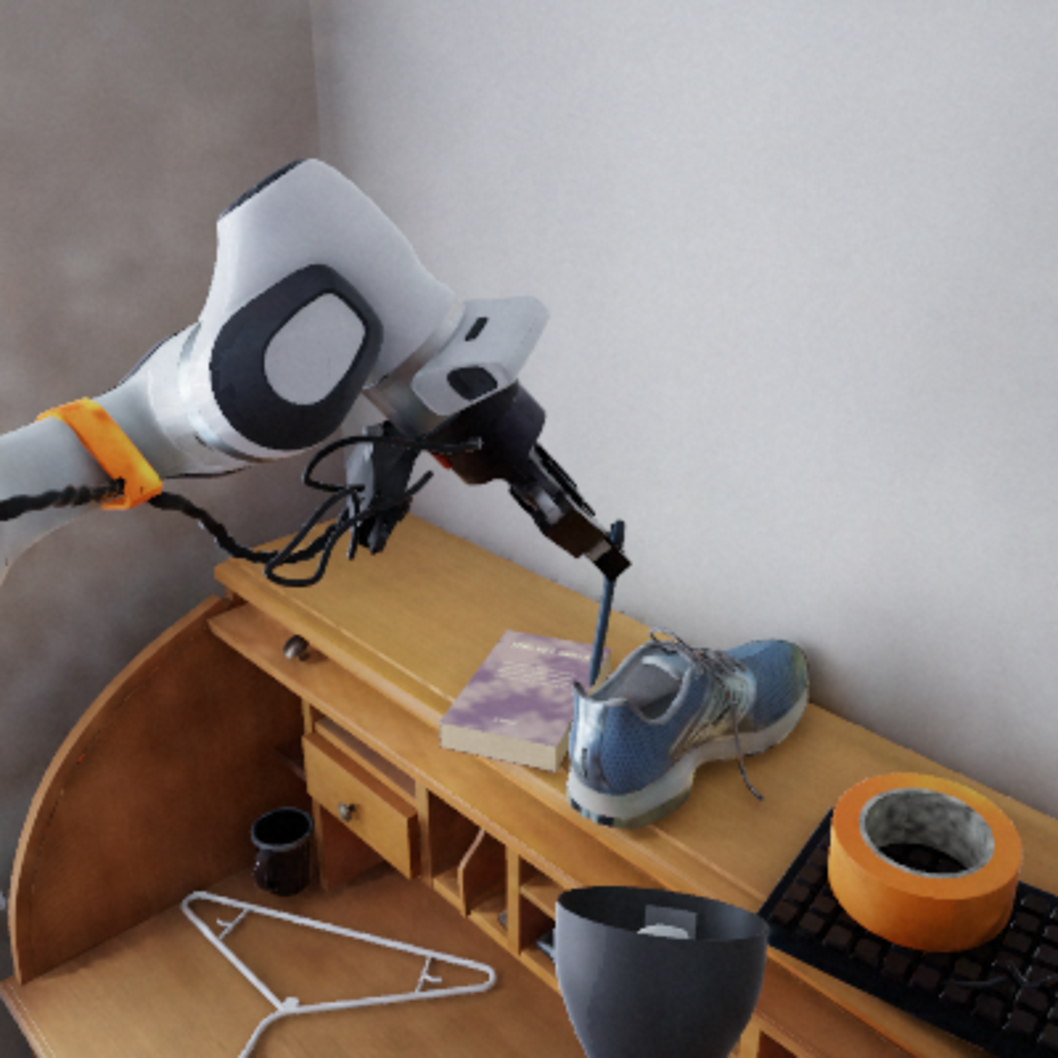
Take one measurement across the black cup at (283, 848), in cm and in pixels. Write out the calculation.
Physical size ≈ 10.9 cm
Opposite edges: (283, 807), (283, 896)
Size in pixels = 896 − 807 = 89 px
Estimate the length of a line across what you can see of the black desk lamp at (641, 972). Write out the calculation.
Physical size ≈ 12.0 cm
Opposite edges: (555, 972), (764, 972)
Size in pixels = 764 − 555 = 209 px
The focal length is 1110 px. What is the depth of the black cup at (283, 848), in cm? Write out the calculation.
Distance from the camera = focal length × physical size ÷ size in pixels = 1110 × 10.9 ÷ 89 = 135.9 cm
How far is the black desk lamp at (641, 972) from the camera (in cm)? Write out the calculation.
Distance from the camera = focal length × physical size ÷ size in pixels = 1110 × 12.0 ÷ 209 = 63.7 cm
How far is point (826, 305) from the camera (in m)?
0.884
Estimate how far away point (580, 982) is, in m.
0.629
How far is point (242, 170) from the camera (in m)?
1.287
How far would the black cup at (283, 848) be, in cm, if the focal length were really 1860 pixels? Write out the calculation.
Distance from the camera = focal length × physical size ÷ size in pixels = 1860 × 10.9 ÷ 89 = 227.8 cm
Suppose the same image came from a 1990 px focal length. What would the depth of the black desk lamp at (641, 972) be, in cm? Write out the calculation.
Distance from the camera = focal length × physical size ÷ size in pixels = 1990 × 12.0 ÷ 209 = 114.3 cm
